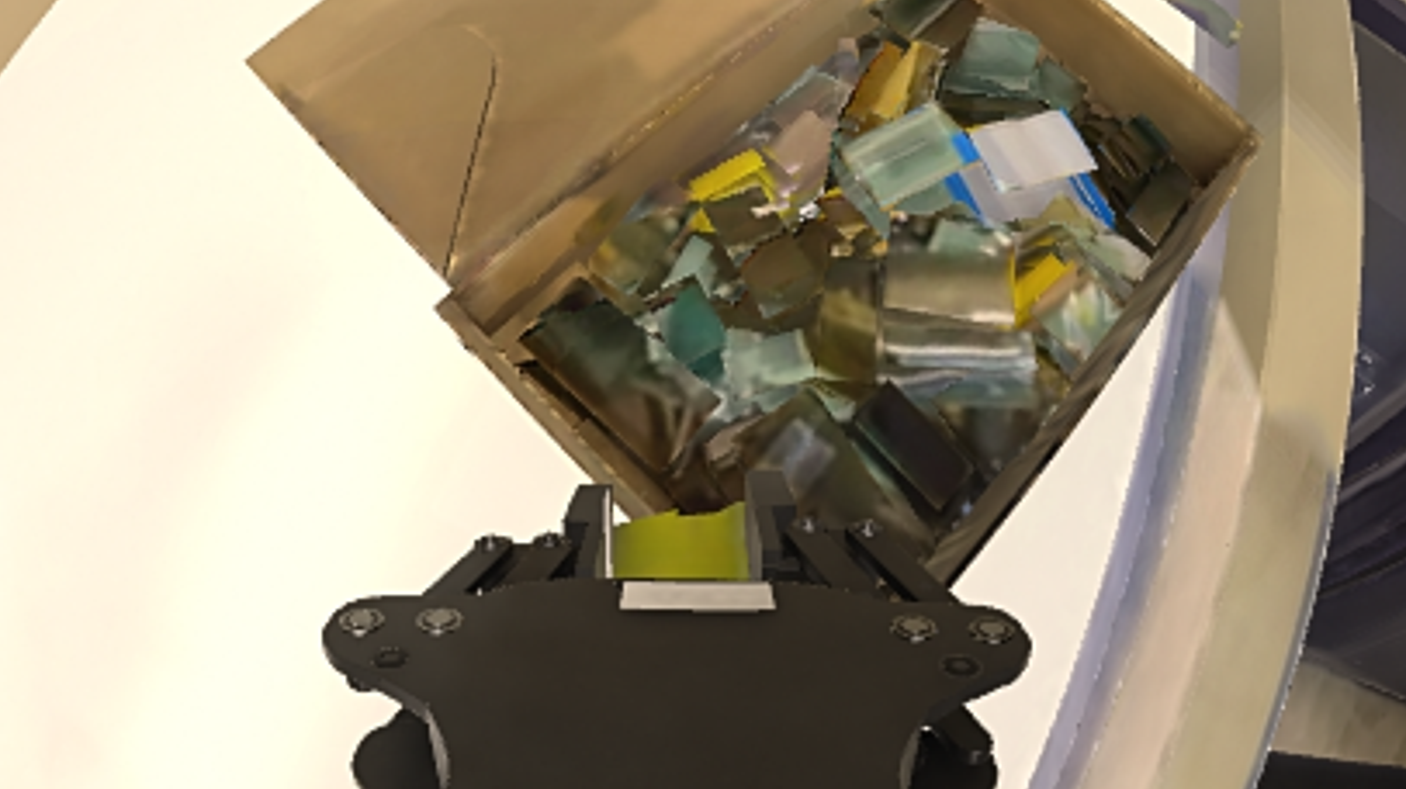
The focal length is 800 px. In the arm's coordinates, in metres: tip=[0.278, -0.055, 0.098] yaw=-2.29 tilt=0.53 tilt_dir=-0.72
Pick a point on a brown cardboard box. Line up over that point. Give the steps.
Brown cardboard box: at (632, 77)
Where the gripper would land: (680, 537)
Offset right in the image ≈ -0.015 m
Offset up in the image ≈ 0.131 m
Image right, in the arm's axes = (cos(yaw), sin(yaw)) = (cos(-2.29), sin(-2.29)) = (-0.659, -0.752)
Image up, in the arm's axes = (-sin(yaw), cos(yaw)) = (0.752, -0.659)
Move = offset right · image right + offset up · image up = -0.015 · (-0.659, -0.752) + 0.131 · (0.752, -0.659) = (0.108, -0.075) m
Target = tip + move = (0.278, -0.055) + (0.108, -0.075) = (0.386, -0.130) m
Distance to move = √(0.108² + (-0.075)²) = 0.131 m
Lined up before moving (within 0.02 m)? 0.131 ≥ 0.02, so no
